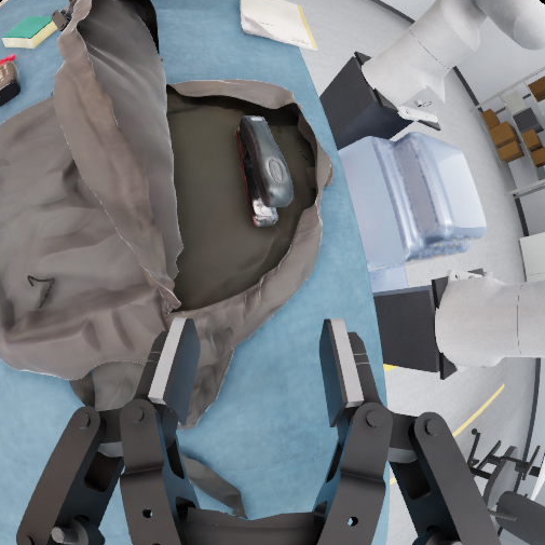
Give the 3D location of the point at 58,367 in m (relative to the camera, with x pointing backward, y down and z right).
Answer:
(-0.171, 0.081, -0.186)

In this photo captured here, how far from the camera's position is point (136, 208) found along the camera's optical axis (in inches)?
4.81

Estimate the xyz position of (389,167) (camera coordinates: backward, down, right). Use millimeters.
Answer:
(-450, -200, 221)

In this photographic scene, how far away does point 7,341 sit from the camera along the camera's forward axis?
14.9 cm

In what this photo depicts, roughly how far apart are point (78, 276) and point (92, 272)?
0.61 inches

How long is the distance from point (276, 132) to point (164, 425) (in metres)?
0.327

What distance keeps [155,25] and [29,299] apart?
1.003ft

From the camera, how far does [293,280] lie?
0.266 meters

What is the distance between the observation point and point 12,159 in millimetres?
176

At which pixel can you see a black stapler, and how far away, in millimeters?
(257, 142), 235 millimeters

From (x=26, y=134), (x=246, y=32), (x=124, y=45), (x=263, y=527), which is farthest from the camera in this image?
(x=246, y=32)

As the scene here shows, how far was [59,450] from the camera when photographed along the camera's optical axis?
0.161 ft

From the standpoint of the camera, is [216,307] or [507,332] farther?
[507,332]

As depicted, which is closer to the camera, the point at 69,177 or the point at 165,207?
the point at 165,207

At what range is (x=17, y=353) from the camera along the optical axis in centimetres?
15.4

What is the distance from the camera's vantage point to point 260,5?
355 mm

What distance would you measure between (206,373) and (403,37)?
0.610m

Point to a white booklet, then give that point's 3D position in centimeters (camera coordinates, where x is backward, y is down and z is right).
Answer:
[259,8], at (-35.1, -53.2, -2.5)

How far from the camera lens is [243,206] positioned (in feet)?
0.919
